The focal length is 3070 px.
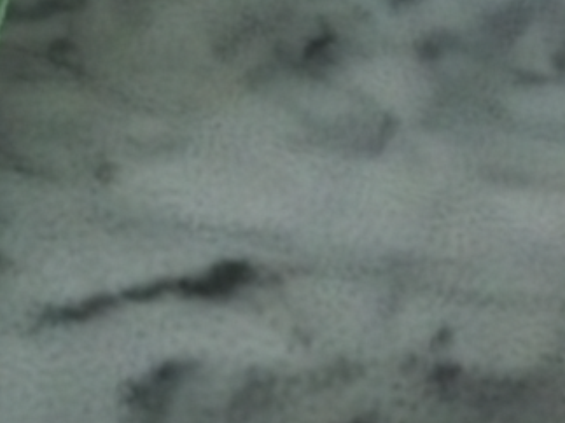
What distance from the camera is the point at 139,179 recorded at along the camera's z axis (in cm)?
43.7

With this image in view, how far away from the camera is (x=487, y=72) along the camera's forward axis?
45.6 centimetres

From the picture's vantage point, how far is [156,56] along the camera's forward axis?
0.445 meters

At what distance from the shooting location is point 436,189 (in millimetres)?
446

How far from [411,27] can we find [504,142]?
0.073 ft

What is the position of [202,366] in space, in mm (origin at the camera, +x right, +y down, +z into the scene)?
(-11, 22, 428)

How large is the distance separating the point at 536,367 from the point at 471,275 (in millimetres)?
16

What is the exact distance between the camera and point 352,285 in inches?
17.22

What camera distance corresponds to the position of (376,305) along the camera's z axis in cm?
43.7

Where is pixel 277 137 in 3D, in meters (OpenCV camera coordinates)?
(-0.001, -0.011, 0.444)

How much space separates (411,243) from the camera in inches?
17.40

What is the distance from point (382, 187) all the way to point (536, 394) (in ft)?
0.122

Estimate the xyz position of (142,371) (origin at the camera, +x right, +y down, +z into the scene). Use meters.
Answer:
(-0.019, 0.022, 0.426)

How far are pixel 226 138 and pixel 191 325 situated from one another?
0.097 ft

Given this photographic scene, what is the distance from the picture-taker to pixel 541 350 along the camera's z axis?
17.30 inches

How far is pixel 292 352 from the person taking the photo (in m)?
0.431
